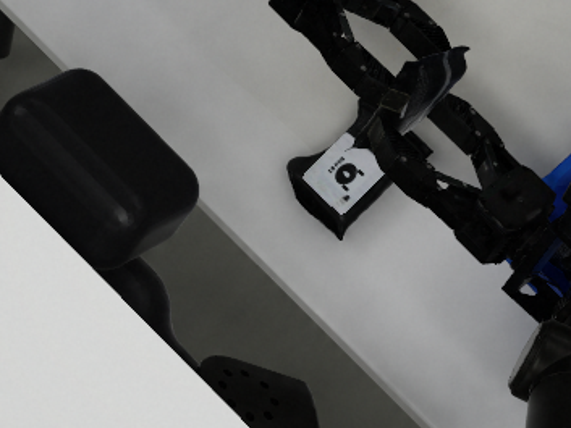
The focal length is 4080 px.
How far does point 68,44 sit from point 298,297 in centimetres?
32.8

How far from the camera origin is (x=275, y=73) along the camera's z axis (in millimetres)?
3837

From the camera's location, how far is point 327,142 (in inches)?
150.38

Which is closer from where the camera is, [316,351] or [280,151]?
[280,151]

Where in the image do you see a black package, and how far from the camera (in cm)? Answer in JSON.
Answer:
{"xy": [435, 79], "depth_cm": 359.5}

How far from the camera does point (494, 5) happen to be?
3851 millimetres

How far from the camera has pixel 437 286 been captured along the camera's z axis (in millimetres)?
3783

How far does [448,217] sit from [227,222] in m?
0.292

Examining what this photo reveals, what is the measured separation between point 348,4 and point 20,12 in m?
0.372

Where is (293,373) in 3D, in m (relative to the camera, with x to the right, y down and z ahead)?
(0.009, 0.178, 4.538)

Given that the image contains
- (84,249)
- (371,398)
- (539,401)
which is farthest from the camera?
(371,398)

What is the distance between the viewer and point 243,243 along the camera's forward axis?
3800 millimetres

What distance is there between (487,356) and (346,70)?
34.2 centimetres

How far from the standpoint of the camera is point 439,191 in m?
3.587

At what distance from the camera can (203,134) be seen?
12.544 feet

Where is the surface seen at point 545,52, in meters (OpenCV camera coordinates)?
(0.245, -0.152, 3.839)

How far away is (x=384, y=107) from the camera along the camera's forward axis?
359.4 centimetres

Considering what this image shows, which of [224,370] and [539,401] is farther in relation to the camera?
[539,401]
